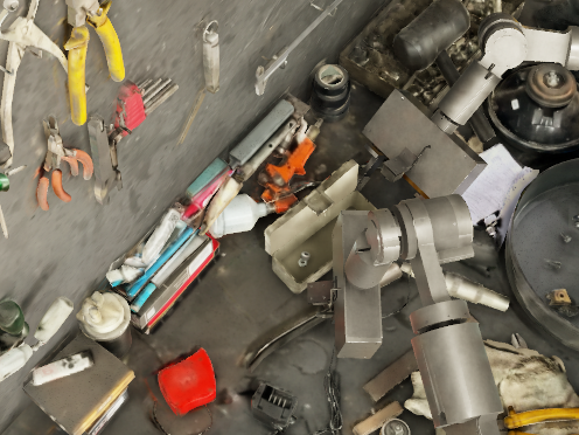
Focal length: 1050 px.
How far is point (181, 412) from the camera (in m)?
1.39
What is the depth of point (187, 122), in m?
1.35
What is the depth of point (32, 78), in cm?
100.5
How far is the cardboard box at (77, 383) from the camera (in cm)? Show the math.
Real size ≈ 10.9 cm
Endpoints: (49, 414), (108, 351)
Size in pixels = √((108 - 49)² + (414 - 351)²) = 86 px
Distance = focal length × real size / size in pixels = 1050 × 10.9 / 86 = 133.1 cm
